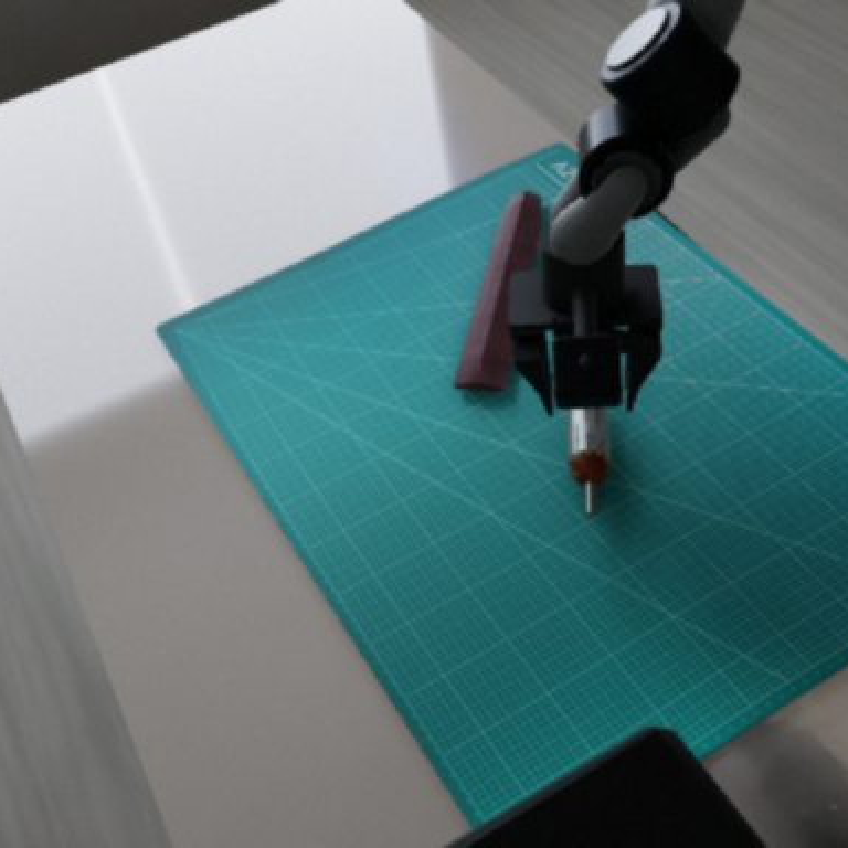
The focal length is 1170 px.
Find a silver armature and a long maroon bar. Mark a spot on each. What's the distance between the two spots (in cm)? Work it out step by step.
Silver armature: at (595, 429), depth ≈ 87.1 cm
Long maroon bar: at (484, 343), depth ≈ 96.7 cm
Offset in the image plane ≈ 10.6 cm
Depth offset = 96.7 - 87.1 = 9.6 cm
Straight-line distance = √(offset in the image plane² + depth offset²) = √(10.6² + 9.6²) = 14.3 cm
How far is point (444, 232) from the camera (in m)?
1.105
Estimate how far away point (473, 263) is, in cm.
106.9
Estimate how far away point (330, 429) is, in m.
0.947
